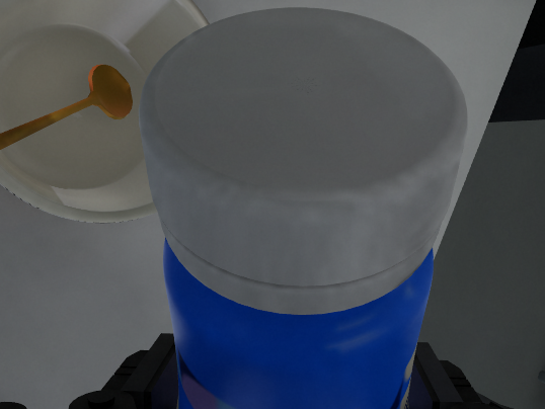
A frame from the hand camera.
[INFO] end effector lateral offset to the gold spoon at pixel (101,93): 8.3 centimetres left.
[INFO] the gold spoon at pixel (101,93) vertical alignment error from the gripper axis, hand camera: 8.2 centimetres up.
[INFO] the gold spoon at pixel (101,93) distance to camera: 23.1 centimetres.
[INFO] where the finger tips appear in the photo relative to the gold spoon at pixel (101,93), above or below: Below.
